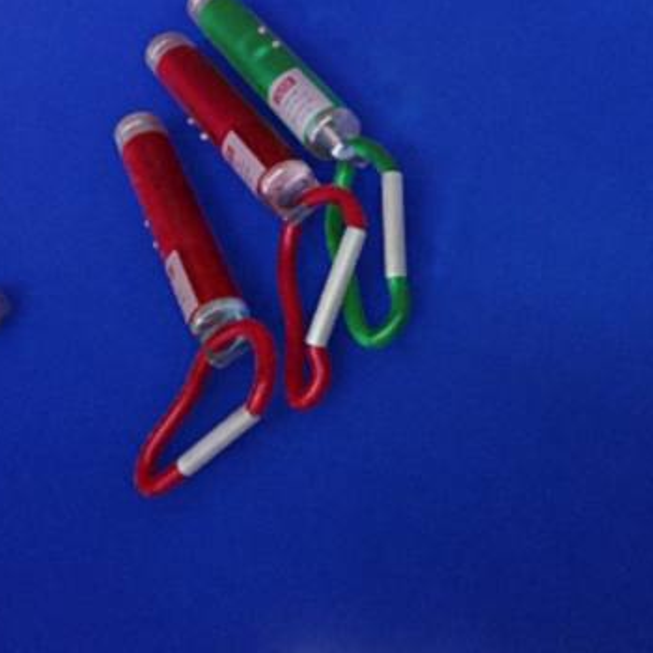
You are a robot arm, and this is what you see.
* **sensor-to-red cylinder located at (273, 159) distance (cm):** 19.4
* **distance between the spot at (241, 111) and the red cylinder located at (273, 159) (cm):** 1.9
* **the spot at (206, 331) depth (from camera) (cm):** 19.3
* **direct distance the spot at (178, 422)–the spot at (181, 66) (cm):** 8.6
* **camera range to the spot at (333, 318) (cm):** 18.3
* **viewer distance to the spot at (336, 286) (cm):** 18.2
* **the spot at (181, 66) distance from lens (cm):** 21.8
